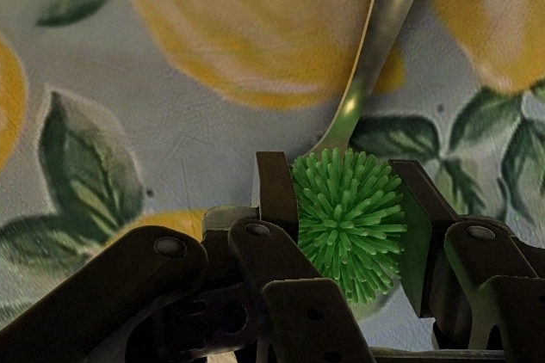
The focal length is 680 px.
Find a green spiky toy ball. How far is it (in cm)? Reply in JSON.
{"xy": [355, 235], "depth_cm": 15.5}
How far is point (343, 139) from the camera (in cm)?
18.2
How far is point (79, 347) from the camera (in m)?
0.093
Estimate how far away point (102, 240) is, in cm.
20.1
